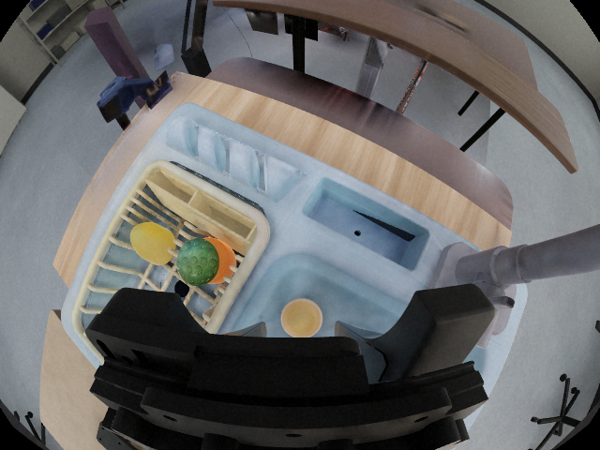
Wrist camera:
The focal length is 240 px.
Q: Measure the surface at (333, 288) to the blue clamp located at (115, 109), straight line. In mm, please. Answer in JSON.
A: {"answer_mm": 367}
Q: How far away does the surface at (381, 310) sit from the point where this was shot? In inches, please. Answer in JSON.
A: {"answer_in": 7.7}
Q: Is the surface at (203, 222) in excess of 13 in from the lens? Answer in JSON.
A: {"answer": false}
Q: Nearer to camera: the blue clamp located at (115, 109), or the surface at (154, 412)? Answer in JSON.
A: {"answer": "surface at (154, 412)"}
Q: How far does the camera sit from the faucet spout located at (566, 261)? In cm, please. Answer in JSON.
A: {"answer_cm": 5.8}
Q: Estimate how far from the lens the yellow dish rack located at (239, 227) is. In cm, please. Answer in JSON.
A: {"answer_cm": 20.5}
